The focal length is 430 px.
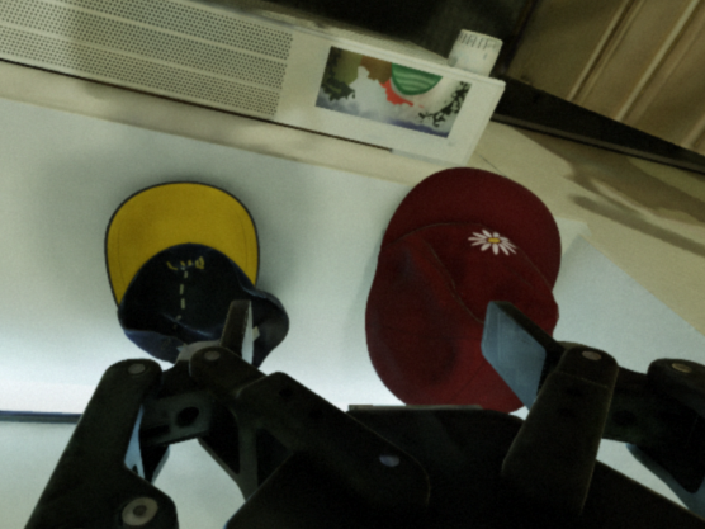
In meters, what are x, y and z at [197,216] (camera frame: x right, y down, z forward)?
(-0.177, -0.053, 0.449)

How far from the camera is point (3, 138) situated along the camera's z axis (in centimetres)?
38.2

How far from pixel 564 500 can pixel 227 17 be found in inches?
23.32

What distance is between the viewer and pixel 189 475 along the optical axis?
0.540m

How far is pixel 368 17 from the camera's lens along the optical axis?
1109 mm

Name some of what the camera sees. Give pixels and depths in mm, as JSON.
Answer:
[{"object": "small white cylinder", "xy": [483, 52], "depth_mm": 624}]

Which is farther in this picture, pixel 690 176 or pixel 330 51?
pixel 690 176

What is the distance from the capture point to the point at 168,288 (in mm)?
501

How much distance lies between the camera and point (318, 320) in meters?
0.597

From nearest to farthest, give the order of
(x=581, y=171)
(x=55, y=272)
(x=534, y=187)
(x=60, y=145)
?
1. (x=60, y=145)
2. (x=55, y=272)
3. (x=534, y=187)
4. (x=581, y=171)

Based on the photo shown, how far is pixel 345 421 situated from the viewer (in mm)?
81

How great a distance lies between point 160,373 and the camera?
10.0 centimetres

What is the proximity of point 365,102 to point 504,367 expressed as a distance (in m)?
0.529

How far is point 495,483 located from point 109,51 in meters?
0.622

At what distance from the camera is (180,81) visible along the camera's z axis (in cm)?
54.2

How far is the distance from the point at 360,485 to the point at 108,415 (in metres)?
0.054

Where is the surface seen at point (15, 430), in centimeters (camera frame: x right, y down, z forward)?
(-46.7, 22.8, 51.1)

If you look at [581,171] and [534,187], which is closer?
[534,187]
